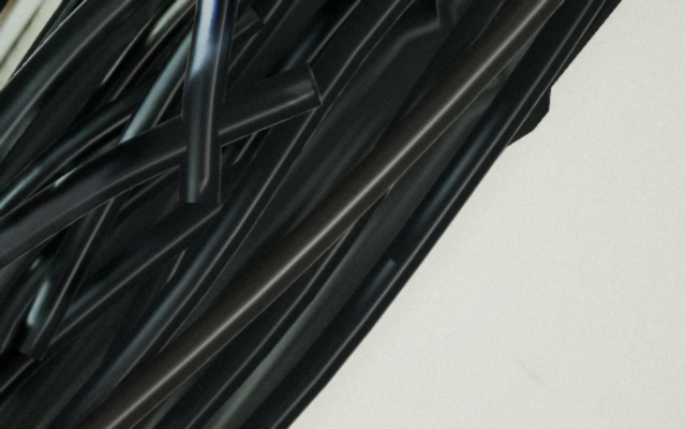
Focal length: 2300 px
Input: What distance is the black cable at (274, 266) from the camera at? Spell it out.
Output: twenty inches
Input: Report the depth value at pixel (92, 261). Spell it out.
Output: twenty-one inches
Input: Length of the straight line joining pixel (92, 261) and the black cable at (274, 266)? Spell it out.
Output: two inches
